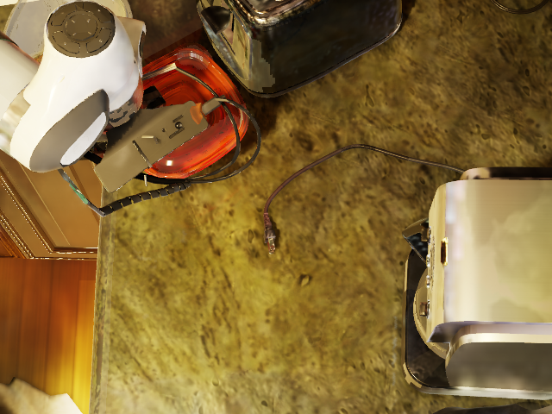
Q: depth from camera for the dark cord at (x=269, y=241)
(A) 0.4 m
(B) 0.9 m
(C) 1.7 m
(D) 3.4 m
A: (C)
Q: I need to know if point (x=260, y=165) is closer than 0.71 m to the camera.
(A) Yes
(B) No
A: (B)
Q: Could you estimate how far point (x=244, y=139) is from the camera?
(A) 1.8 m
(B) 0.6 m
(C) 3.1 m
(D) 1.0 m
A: (A)
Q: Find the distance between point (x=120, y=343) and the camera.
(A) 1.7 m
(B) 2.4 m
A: (A)
